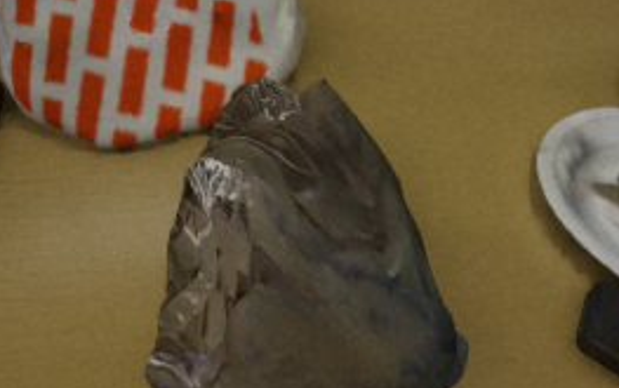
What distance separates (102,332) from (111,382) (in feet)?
0.11

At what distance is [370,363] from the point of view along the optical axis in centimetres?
20.4

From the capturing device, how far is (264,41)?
42.5cm

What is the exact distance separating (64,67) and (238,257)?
0.966 feet

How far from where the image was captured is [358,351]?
0.20 metres

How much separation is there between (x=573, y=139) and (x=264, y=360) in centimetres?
34.8

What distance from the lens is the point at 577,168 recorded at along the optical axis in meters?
0.40

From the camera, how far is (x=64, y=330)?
0.28 metres

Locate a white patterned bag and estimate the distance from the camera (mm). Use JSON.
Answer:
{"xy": [149, 1], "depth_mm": 395}

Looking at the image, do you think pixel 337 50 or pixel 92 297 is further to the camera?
pixel 337 50

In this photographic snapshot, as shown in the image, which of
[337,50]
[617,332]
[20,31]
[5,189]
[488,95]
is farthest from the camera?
[337,50]

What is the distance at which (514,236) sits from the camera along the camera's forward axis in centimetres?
34.5

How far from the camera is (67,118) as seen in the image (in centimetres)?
38.6

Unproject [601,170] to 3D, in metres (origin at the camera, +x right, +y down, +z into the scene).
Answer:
(0.255, -0.022, 0.394)

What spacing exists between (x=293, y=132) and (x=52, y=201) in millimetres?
226

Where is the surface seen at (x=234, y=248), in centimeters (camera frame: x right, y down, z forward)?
(-4.3, 2.9, 23.1)

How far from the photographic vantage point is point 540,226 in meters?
0.35

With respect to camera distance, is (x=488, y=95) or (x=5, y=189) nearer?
(x=5, y=189)
